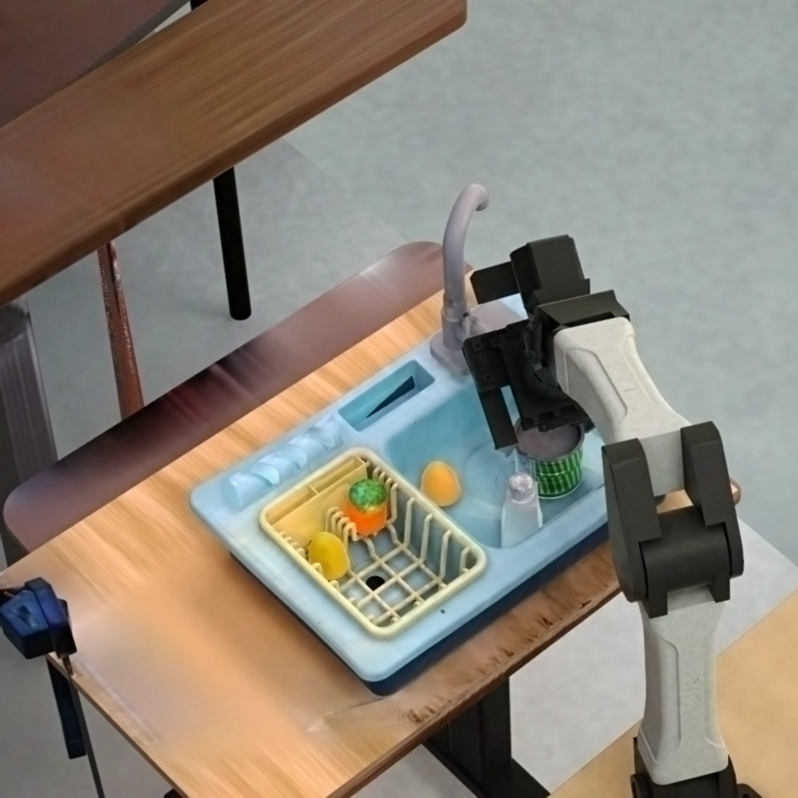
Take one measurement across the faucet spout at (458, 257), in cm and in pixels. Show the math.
Physical span ≈ 12.6 cm
Edge pixels: (447, 315), (474, 183)
Span in the image = √((474 - 447)² + (315 - 183)²) = 135 px
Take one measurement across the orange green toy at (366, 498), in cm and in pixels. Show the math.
Physical span ≈ 5.2 cm
Edge pixels: (366, 478), (366, 534)
Span in the image = 534 - 478 = 56 px
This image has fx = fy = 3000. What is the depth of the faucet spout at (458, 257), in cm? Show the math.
Depth = focal length · physical span / span in the image = 3000 · 12.6 / 135 = 280.0 cm
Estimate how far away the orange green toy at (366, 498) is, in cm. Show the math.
Depth = focal length · physical span / span in the image = 3000 · 5.2 / 56 = 278.6 cm
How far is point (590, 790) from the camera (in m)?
2.629
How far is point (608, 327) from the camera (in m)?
2.444
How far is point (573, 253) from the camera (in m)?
2.541
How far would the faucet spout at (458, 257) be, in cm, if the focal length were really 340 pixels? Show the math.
Depth = focal length · physical span / span in the image = 340 · 12.6 / 135 = 31.7 cm
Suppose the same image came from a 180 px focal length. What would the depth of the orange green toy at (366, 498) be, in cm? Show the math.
Depth = focal length · physical span / span in the image = 180 · 5.2 / 56 = 16.7 cm
